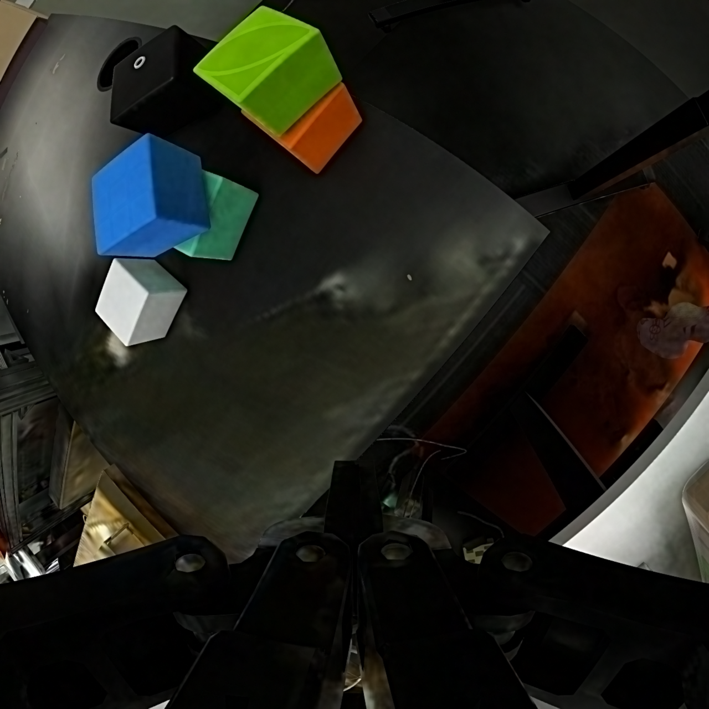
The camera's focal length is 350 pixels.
1. depth of the lime puzzle cube near column 268, row 86
(in millimetres) Format: JSON
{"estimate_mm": 131}
2. depth of the white puzzle cube near column 144, row 308
(in millimetres) Format: JSON
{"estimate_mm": 237}
3. depth of the spot at pixel column 408, row 0
(in millimetres) Format: JSON
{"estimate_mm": 672}
4. depth of the blue puzzle cube near column 166, row 190
(in millimetres) Format: JSON
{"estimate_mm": 160}
